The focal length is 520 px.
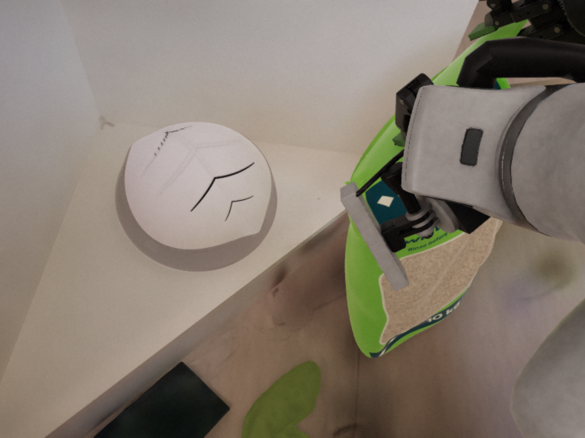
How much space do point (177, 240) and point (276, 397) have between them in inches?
10.90

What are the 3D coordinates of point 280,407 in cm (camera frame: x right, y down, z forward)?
(-1.7, 26.8, 73.7)

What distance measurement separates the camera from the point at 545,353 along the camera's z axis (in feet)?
0.875

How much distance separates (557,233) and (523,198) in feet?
0.087

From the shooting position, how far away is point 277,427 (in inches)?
28.53

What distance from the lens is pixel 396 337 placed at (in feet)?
2.602

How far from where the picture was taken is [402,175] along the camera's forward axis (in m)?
0.313

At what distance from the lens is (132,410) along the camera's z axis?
2.387 ft

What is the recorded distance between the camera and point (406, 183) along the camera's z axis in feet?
1.008

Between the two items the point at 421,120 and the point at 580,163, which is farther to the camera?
the point at 421,120

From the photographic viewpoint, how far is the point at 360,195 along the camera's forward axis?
356mm

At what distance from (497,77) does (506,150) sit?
0.191 feet

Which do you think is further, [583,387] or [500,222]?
[500,222]

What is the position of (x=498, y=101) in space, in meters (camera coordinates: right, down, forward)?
(0.115, -0.066, 0.290)

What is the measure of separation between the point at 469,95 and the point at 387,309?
419mm

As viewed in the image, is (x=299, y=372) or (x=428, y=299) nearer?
(x=428, y=299)

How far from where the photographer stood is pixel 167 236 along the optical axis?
64.7cm

